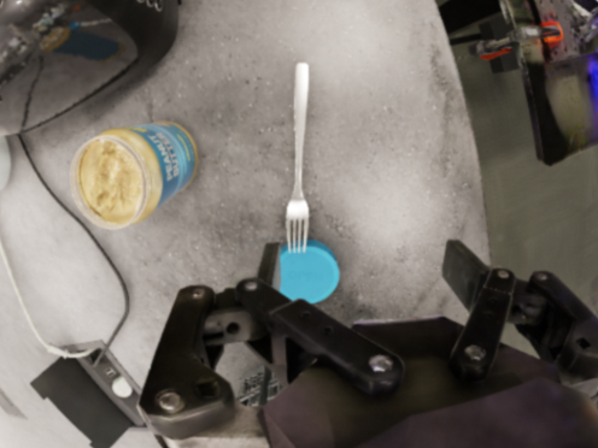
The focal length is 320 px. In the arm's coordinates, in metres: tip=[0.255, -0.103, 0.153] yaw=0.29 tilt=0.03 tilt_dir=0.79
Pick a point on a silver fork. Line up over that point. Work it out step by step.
Silver fork: pixel (293, 206)
Where the gripper would land: (331, 182)
Gap right in the image ~ -0.038 m
Gap up in the image ~ -0.024 m
Image right, in the arm's axes = (cos(yaw), sin(yaw)) = (cos(0.29), sin(0.29)) = (0.958, 0.286)
Image up, in the arm's axes = (-sin(yaw), cos(yaw)) = (-0.286, 0.958)
Move = gap right * image right + gap up * image up = -0.038 * (0.958, 0.286) + (-0.024) * (-0.286, 0.958) = (-0.030, -0.034) m
Target = tip + move = (0.255, -0.103) + (-0.030, -0.034) = (0.225, -0.137) m
Distance to move = sqrt((-0.030)**2 + (-0.034)**2) = 0.045 m
Lined up already (within 0.02 m)? 0.045 >= 0.02, so no
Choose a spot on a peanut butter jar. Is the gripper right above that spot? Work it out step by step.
Peanut butter jar: pixel (153, 161)
Where the gripper would land: (331, 182)
Gap right in the image ~ -0.137 m
Gap up in the image ~ 0.040 m
Image right, in the arm's axes = (cos(yaw), sin(yaw)) = (cos(0.29), sin(0.29)) = (0.958, 0.286)
Image up, in the arm's axes = (-sin(yaw), cos(yaw)) = (-0.286, 0.958)
Move = gap right * image right + gap up * image up = -0.137 * (0.958, 0.286) + 0.040 * (-0.286, 0.958) = (-0.143, -0.001) m
Target = tip + move = (0.255, -0.103) + (-0.143, -0.001) = (0.112, -0.104) m
Distance to move = sqrt((-0.143)**2 + (-0.001)**2) = 0.143 m
Lined up (within 0.02 m)? 0.143 >= 0.02, so no
